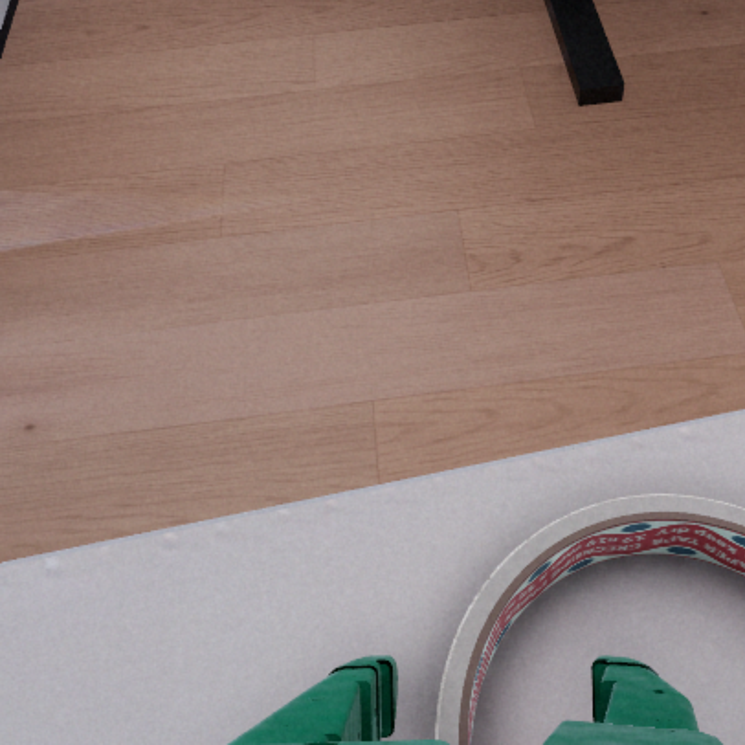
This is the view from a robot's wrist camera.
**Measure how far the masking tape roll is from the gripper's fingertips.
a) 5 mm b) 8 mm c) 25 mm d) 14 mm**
c) 25 mm

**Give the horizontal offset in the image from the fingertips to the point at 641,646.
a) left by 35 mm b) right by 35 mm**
b) right by 35 mm

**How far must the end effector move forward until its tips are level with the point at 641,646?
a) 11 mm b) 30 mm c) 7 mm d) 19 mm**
b) 30 mm

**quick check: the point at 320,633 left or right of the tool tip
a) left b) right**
a) left

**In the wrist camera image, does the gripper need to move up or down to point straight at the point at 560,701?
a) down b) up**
a) down

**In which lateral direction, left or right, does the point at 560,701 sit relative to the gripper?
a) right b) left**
a) right

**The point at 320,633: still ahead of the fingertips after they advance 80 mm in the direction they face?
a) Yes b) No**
b) No

